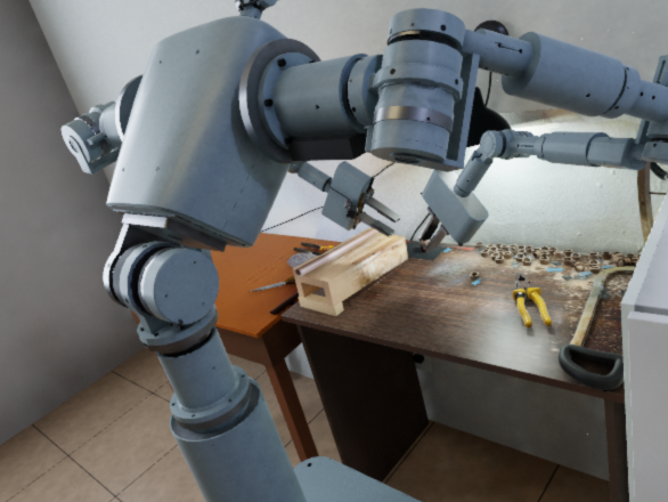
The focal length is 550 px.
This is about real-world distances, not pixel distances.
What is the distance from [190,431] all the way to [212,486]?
0.10m

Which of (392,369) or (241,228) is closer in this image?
(241,228)

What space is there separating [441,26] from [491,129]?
659mm

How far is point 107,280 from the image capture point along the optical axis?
2.717ft

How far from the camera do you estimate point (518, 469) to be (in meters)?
1.69

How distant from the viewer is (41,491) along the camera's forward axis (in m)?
2.15

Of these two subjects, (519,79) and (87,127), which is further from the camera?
(87,127)

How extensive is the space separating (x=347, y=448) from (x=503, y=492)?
0.48m

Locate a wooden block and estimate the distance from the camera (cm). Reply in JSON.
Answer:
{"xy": [357, 260], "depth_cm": 139.0}

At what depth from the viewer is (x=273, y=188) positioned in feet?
2.65

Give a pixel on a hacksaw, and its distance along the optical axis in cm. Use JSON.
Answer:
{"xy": [599, 359], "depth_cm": 94.9}

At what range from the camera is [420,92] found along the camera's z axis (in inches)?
22.75

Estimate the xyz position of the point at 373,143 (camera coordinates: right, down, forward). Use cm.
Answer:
(4.3, -11.9, 60.9)

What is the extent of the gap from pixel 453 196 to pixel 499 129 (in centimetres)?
19.9

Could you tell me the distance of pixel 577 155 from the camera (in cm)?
86.6

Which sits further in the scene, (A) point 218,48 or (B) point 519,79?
(A) point 218,48

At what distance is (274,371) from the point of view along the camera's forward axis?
1500 mm

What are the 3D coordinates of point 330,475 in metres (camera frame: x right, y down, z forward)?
(-0.010, 0.571, 1.388)

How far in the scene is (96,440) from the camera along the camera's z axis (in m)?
2.36

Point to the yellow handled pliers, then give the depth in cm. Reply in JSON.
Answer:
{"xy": [520, 284], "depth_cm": 121.9}
